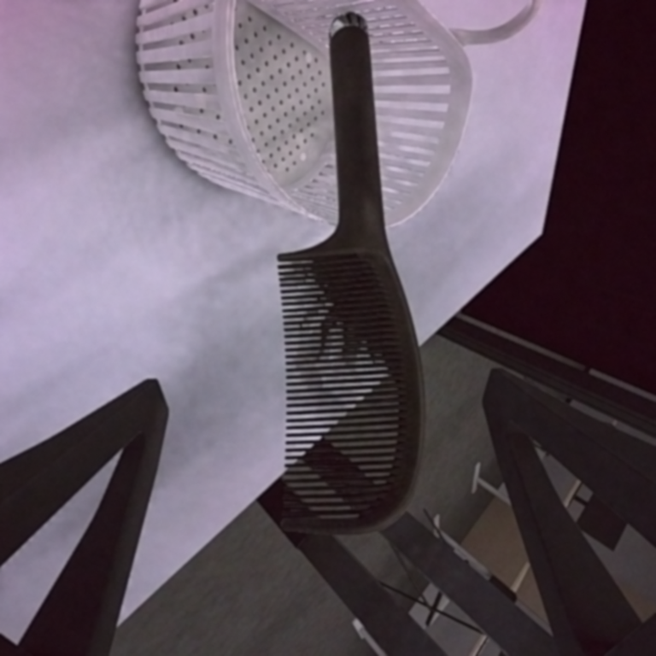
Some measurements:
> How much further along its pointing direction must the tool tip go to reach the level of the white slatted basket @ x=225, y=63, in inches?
2.3 inches
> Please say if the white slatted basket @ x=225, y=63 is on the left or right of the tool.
Left
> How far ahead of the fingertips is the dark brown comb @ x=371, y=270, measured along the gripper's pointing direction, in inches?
2.2 inches
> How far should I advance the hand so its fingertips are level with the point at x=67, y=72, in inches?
4.4 inches
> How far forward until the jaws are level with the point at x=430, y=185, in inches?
5.2 inches
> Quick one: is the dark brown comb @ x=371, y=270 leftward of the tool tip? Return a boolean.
False
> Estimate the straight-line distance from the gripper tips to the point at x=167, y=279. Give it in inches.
6.0 inches
